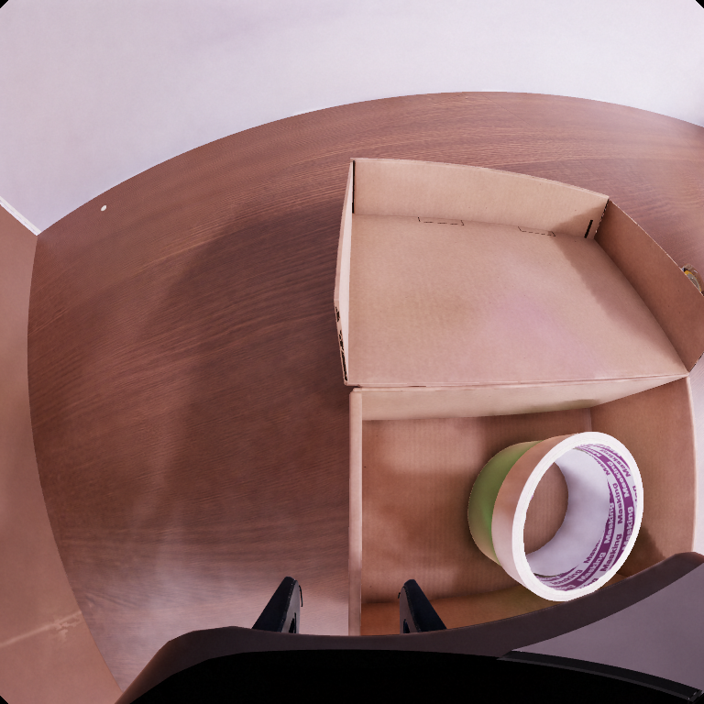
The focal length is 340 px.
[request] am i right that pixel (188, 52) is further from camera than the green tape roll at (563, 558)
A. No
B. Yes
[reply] B
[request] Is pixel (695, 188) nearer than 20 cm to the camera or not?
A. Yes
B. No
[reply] B
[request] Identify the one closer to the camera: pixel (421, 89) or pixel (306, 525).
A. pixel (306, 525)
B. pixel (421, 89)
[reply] A
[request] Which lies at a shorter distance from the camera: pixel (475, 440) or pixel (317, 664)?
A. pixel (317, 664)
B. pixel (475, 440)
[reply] A
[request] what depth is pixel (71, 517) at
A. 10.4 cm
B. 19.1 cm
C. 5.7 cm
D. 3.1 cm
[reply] B
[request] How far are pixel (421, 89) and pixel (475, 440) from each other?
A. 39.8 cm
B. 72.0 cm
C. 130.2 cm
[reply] A
